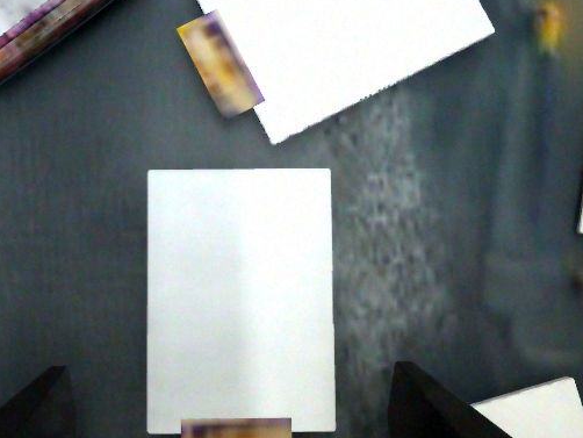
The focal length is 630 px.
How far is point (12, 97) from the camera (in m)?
0.145
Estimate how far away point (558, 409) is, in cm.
13.8
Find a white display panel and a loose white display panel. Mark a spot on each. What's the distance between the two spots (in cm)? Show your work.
White display panel: pixel (266, 301), depth ~ 13.9 cm
Loose white display panel: pixel (309, 9), depth ~ 14.5 cm
Difference across the image ~ 6.7 cm
Depth difference = 14.5 - 13.9 = 0.6 cm
Distance = sqrt(difference across the image**2 + depth difference**2) = sqrt(6.7**2 + 0.6**2) = 6.7 cm
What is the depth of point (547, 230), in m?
0.144
